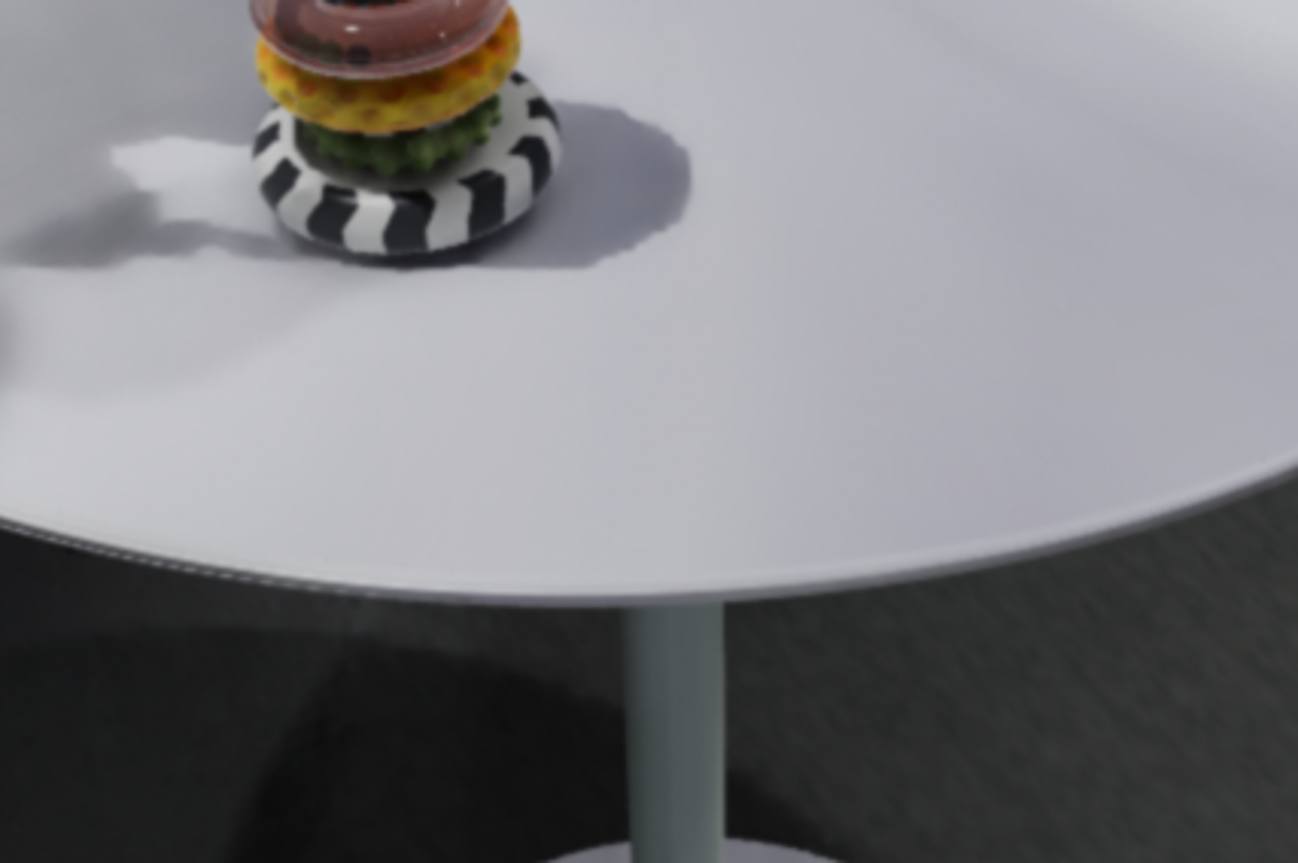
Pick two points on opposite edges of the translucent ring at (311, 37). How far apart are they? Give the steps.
True span ≈ 7.9 cm
Edges: (258, 34), (507, 5)
Span in pixels = sqrt((507 - 258)^2 + (34 - 5)^2) = 251 px
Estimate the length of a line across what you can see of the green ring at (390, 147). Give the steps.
True span ≈ 5.9 cm
Edges: (319, 154), (494, 126)
Span in pixels = sqrt((494 - 319)^2 + (154 - 126)^2) = 177 px
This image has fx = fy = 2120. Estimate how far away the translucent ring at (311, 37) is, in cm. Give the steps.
Distance = focal length * true span / span in pixels = 2120 * 7.9 / 251 = 66.7 cm
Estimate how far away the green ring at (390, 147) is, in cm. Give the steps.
Distance = focal length * true span / span in pixels = 2120 * 5.9 / 177 = 70.7 cm
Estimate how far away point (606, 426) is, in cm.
65.5
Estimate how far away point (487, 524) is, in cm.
61.7
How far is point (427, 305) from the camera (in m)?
0.70
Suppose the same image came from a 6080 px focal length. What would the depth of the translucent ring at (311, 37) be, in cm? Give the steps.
Distance = focal length * true span / span in pixels = 6080 * 7.9 / 251 = 191.4 cm
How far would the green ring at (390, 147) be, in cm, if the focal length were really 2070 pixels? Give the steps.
Distance = focal length * true span / span in pixels = 2070 * 5.9 / 177 = 69.0 cm
